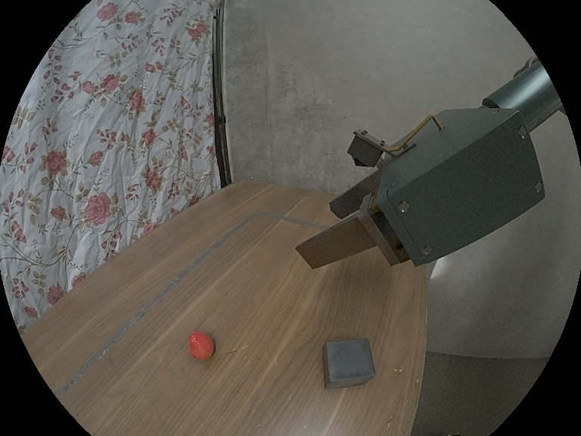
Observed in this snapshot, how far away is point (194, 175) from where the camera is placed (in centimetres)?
68.2

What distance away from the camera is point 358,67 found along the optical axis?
481mm

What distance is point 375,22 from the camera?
1.223 ft

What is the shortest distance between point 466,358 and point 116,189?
1.891 metres

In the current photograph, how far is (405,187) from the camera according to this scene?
7.6 cm

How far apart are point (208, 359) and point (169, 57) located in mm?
791

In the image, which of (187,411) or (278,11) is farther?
(278,11)

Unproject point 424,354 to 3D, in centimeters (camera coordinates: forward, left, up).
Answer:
(21.3, -20.4, -20.8)

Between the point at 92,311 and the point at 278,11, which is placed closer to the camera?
the point at 92,311

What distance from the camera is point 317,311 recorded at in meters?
0.312

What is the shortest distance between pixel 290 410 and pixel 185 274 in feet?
1.085

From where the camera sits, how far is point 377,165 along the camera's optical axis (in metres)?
0.185

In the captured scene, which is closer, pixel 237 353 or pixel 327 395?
pixel 327 395

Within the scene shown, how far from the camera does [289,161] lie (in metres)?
0.753

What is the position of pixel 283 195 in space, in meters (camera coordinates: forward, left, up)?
(0.718, 0.026, 0.079)

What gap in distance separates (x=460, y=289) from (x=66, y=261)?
136.6cm

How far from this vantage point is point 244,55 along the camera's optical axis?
60.8 cm
